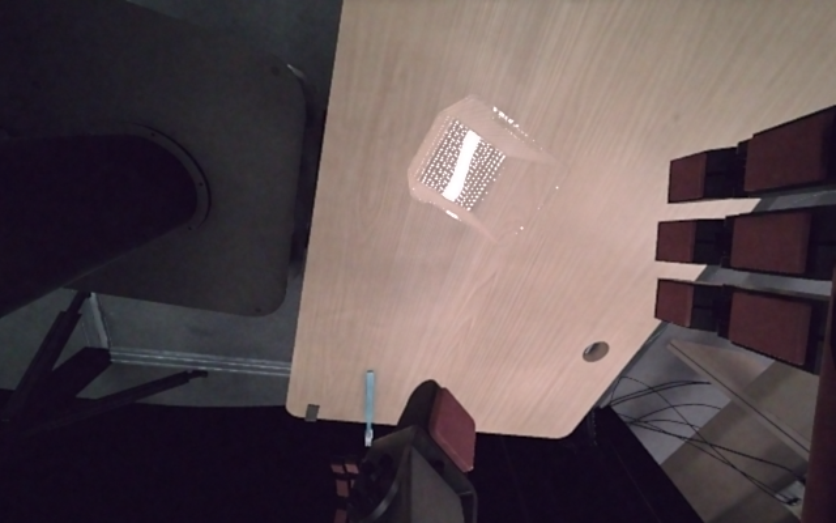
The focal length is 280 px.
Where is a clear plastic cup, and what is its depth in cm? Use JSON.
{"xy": [486, 165], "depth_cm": 33.3}
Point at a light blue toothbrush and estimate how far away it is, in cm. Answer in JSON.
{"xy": [367, 408], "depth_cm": 49.7}
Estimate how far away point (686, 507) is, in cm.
98.7
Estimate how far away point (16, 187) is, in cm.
26.8
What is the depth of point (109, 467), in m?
1.011
